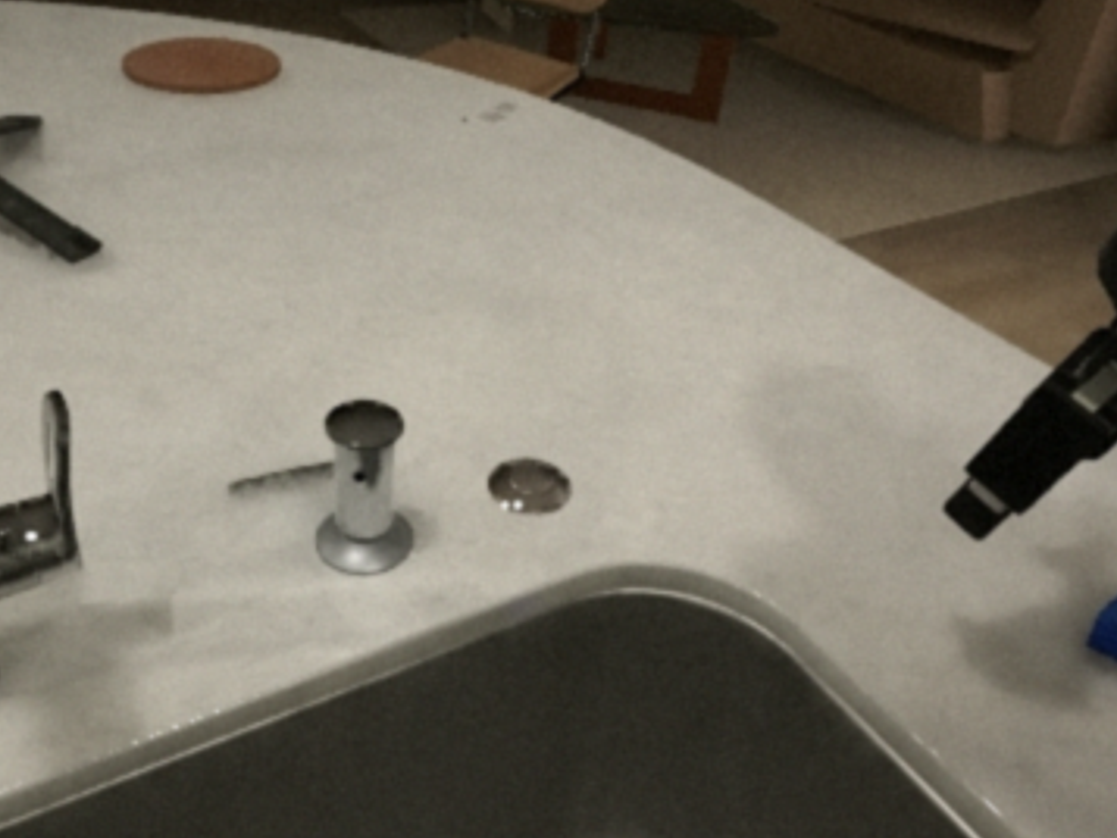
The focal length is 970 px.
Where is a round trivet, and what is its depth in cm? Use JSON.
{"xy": [176, 57], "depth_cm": 108.5}
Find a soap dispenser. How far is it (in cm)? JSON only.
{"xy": [367, 511], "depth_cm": 47.6}
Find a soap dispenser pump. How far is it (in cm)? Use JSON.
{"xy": [380, 558], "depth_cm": 49.1}
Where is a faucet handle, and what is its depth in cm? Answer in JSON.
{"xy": [39, 520], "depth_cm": 39.1}
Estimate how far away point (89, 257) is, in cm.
72.8
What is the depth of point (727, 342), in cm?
69.5
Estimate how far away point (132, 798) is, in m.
0.42
